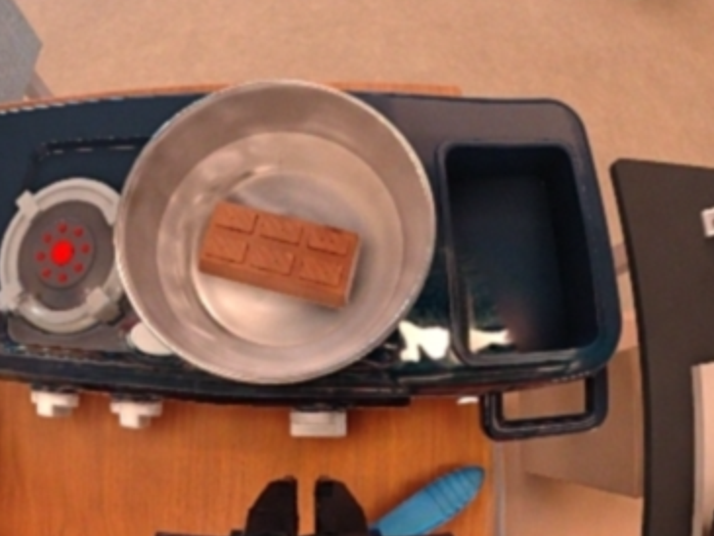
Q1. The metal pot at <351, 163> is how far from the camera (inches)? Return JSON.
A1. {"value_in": 8.5}

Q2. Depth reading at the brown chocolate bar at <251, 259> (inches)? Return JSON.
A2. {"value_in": 7.9}

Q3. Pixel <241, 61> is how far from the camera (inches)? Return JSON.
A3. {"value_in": 45.0}

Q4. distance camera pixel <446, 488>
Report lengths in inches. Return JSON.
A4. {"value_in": 8.9}

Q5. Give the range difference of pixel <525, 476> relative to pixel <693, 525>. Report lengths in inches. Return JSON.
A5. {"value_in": 20.1}

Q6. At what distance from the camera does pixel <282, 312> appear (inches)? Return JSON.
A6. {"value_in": 8.2}

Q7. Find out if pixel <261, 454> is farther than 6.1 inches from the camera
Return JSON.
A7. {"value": true}

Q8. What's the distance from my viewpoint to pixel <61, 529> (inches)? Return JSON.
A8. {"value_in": 8.3}

